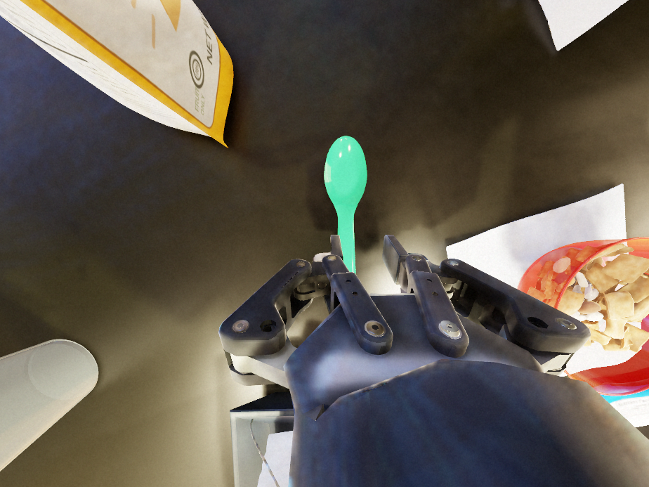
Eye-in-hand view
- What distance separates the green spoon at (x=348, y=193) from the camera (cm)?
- 17.7 cm
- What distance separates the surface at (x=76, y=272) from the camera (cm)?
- 18.0 cm
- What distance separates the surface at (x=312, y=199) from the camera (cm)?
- 17.9 cm
